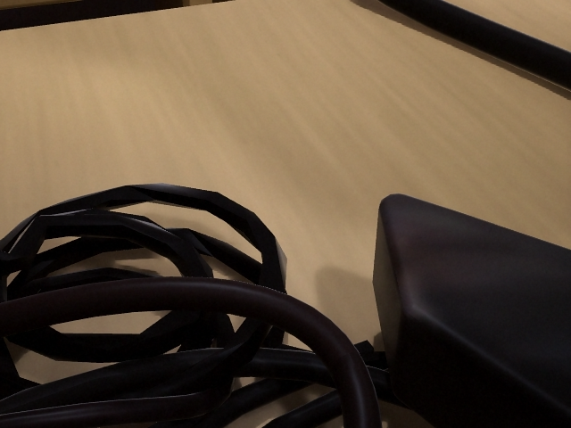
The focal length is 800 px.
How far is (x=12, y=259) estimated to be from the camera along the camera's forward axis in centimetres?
23.4

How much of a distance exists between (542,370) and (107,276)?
14.2 cm

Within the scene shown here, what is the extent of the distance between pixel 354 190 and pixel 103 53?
0.617ft

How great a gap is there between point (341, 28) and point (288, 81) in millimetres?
83

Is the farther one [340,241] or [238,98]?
[238,98]

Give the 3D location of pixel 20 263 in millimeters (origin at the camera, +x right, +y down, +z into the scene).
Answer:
(-79, 15, 237)

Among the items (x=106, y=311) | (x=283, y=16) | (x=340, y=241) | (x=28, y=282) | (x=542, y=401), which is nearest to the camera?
(x=542, y=401)

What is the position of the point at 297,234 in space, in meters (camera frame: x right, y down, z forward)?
(0.005, 0.008, 0.299)

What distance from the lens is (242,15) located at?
19.38 inches

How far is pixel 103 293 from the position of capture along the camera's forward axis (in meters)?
0.200

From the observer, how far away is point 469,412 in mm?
190

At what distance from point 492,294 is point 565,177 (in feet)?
0.525

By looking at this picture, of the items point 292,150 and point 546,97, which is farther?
point 546,97

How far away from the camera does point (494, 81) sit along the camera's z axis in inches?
16.51

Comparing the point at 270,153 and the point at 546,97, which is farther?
the point at 546,97

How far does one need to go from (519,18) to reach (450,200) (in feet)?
0.748

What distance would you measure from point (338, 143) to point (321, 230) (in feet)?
0.229

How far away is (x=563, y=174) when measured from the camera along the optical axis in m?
0.341

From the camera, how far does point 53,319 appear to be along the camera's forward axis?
0.201 metres

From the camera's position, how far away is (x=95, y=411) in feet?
0.606

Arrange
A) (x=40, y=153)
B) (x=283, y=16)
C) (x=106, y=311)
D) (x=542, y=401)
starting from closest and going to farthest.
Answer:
1. (x=542, y=401)
2. (x=106, y=311)
3. (x=40, y=153)
4. (x=283, y=16)

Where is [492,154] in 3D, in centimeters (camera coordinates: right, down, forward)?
(9.2, -2.6, 35.4)

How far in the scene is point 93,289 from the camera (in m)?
0.200
